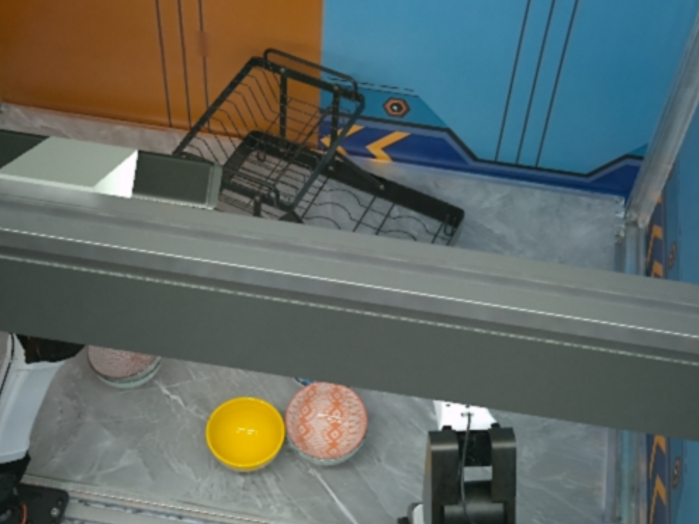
The black dish rack @ (363, 184) lies at roughly 1.95 metres from the camera.
The yellow bowl @ (242, 448) lies at roughly 1.65 metres from the camera.
The spot at pixel (61, 110) lies at roughly 2.11 metres from the camera.
The spot at pixel (543, 155) lies at roughly 2.00 metres from the camera.
The spot at pixel (632, 267) lies at roughly 1.97 metres from the camera.
The spot at pixel (532, 135) lies at roughly 1.97 metres from the camera.
